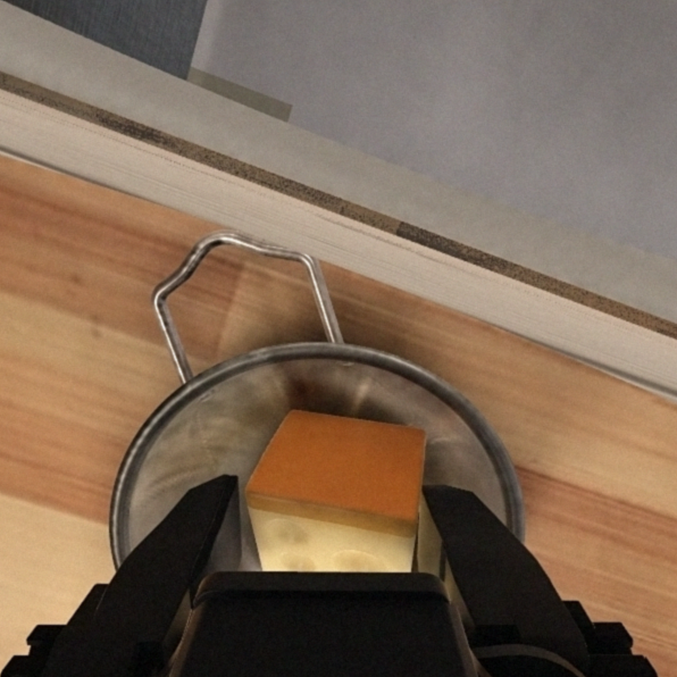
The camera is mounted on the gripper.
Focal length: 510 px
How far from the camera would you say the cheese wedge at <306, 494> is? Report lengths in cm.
10.7cm.
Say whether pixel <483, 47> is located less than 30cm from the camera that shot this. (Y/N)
N.
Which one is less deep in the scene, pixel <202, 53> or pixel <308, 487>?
Pixel <308, 487>.
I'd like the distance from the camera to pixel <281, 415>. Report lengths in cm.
14.0cm.
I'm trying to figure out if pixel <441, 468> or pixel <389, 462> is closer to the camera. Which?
Pixel <389, 462>.
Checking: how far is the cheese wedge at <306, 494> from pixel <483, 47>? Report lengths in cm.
62.1cm.
